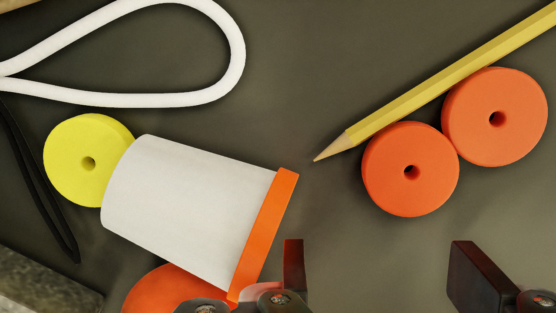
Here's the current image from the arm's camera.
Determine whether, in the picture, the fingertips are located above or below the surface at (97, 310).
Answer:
Above
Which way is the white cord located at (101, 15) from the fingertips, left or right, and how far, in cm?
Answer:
Left 9.7 centimetres
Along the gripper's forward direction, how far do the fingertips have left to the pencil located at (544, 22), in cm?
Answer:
1.3 centimetres
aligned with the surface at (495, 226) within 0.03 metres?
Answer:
No
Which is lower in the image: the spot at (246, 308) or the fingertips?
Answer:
The spot at (246, 308)
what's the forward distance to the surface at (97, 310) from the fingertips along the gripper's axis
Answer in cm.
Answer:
1.4 centimetres
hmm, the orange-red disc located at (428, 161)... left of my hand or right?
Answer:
Right
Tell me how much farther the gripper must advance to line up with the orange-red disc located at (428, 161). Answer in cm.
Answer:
1.1 centimetres
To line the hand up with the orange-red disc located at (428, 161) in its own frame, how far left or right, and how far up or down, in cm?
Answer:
Right 2.0 centimetres, up 3.3 centimetres
